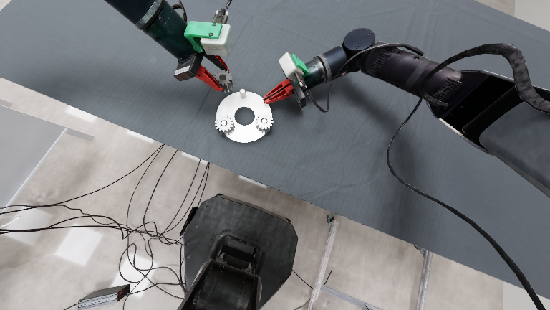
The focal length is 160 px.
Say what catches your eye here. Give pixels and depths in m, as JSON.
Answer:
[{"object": "silver planetary gear", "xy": [270, 125], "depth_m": 0.386}]

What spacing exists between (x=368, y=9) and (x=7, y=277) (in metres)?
2.338

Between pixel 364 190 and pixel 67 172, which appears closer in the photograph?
pixel 364 190

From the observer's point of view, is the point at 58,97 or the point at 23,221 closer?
the point at 58,97

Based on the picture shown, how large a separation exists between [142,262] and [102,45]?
4.151 ft

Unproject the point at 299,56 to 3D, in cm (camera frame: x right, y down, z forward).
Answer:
(7.1, -28.4, 47.5)

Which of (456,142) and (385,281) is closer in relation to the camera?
(456,142)

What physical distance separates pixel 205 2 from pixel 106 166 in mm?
1346

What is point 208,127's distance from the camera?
1.329 ft

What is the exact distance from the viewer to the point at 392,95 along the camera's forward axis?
477 mm

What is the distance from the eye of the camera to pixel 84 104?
38.9cm

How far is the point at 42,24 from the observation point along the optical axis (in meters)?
0.421

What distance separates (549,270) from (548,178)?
22.38 inches

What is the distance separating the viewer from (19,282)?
1007 millimetres

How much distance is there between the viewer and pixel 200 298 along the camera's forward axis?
1.380 feet

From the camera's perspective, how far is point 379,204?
405 mm

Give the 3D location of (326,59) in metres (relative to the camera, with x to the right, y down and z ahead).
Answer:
(0.110, -0.206, 0.355)

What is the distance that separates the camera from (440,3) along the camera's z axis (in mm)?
579
